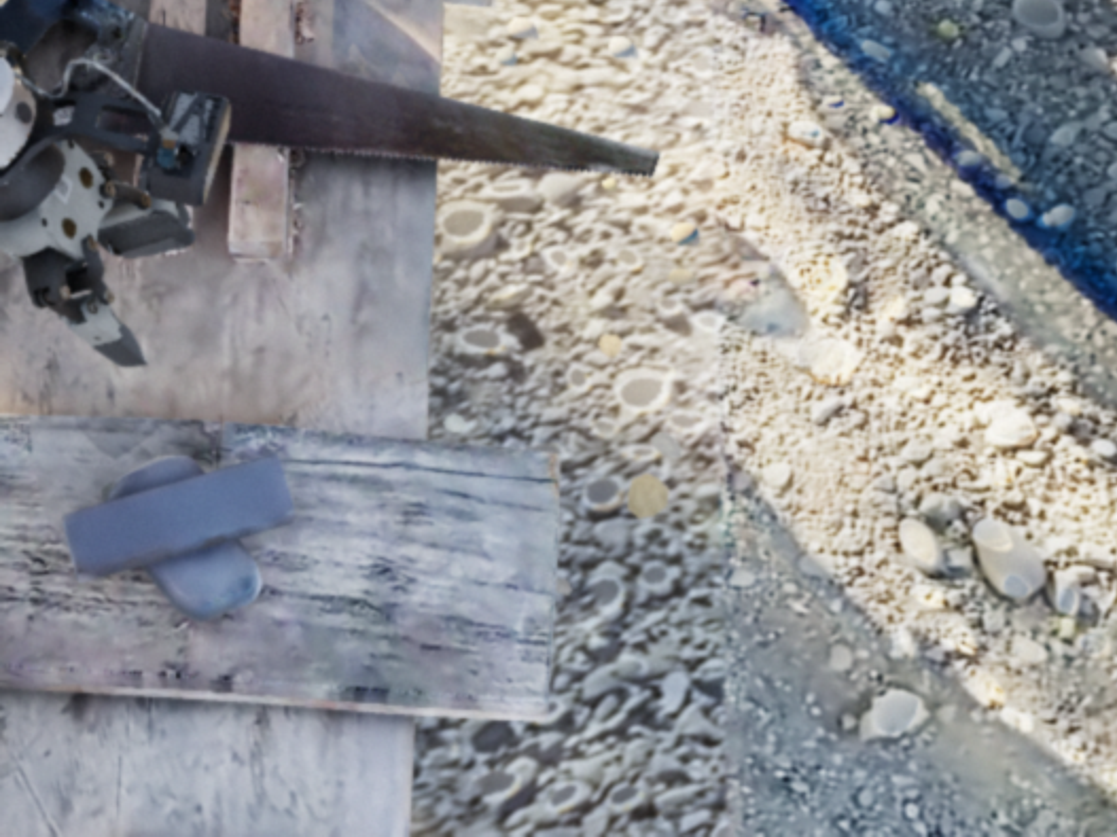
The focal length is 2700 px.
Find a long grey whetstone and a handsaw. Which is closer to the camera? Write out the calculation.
Long grey whetstone: pixel (244, 490), depth ≈ 180.1 cm
Handsaw: pixel (340, 121), depth ≈ 203.3 cm
Depths: 180.1 < 203.3
Answer: long grey whetstone
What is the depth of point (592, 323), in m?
2.895
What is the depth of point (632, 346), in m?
2.884
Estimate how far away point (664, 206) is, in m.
2.986
